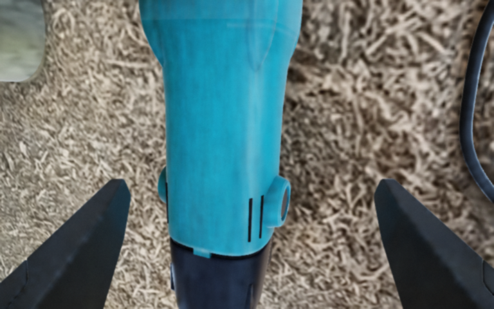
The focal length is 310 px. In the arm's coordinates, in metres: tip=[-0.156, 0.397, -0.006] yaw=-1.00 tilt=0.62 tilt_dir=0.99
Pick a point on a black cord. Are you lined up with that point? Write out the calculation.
Black cord: at (466, 129)
Where the gripper would land if lowered straight down: (276, 160)
Gap right in the picture ≈ 0.088 m
Gap up in the picture ≈ 0.016 m
Picture right, in the arm's axes = (cos(yaw), sin(yaw)) = (cos(-1.00), sin(-1.00)) = (0.540, -0.841)
Picture up, in the arm's axes = (-sin(yaw), cos(yaw)) = (0.841, 0.540)
Move = gap right · picture right + gap up · picture up = 0.088 · (0.540, -0.841) + 0.016 · (0.841, 0.540) = (0.061, -0.065) m
Goal = tip + move = (-0.156, 0.397) + (0.061, -0.065) = (-0.095, 0.332) m
Length of the move = √(0.061² + (-0.065)²) = 0.089 m
Lined up (within 0.02 m)? 0.089 ≥ 0.02, so no
